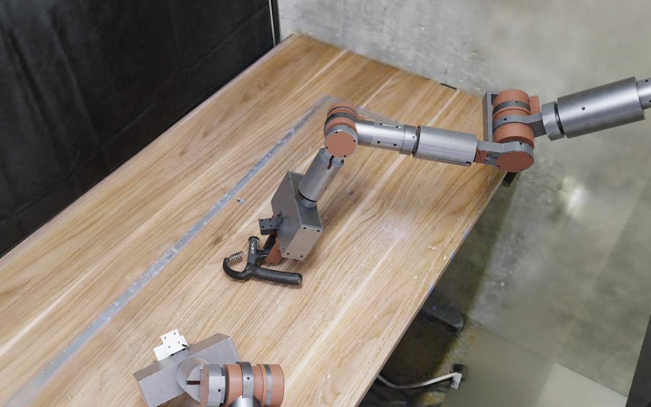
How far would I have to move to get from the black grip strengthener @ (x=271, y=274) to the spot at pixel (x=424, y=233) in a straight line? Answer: 1.1 ft
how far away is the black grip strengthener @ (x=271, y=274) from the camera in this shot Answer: 3.9 ft
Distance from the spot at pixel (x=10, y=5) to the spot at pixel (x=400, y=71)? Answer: 3.3 ft
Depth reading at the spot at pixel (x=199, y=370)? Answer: 2.7 ft
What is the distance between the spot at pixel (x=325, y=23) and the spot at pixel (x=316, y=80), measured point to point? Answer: 0.7 ft
